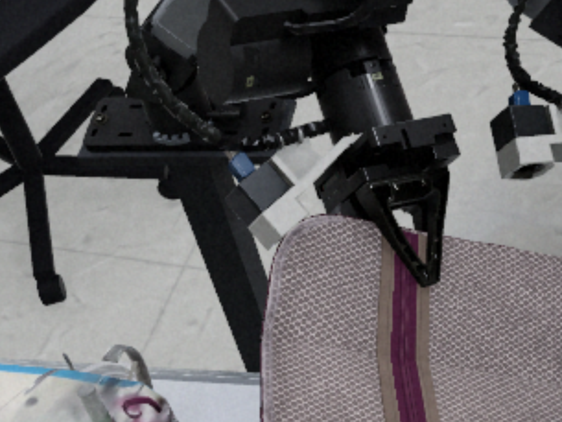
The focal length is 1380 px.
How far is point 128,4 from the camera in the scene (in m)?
0.86

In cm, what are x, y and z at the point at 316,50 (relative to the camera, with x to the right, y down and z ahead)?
(2.3, -10.8, 94.2)

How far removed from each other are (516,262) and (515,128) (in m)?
0.10

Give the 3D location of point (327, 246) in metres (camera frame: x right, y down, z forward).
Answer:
(0.030, 0.023, 0.903)

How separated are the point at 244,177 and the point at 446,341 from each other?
0.17 m

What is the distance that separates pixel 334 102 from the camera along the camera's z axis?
93.2 centimetres

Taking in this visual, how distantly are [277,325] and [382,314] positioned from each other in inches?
2.81

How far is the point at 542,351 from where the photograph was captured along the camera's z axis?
0.93 metres

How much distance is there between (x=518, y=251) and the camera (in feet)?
3.12

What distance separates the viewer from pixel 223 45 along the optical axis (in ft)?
2.96

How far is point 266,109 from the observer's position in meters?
1.35

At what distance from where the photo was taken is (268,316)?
0.88 meters

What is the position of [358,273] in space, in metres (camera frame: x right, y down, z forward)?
(0.050, 0.041, 0.904)

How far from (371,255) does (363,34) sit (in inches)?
5.90

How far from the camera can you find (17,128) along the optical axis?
2380 mm

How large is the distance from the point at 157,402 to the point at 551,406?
256 mm

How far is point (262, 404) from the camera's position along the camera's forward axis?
2.744 ft
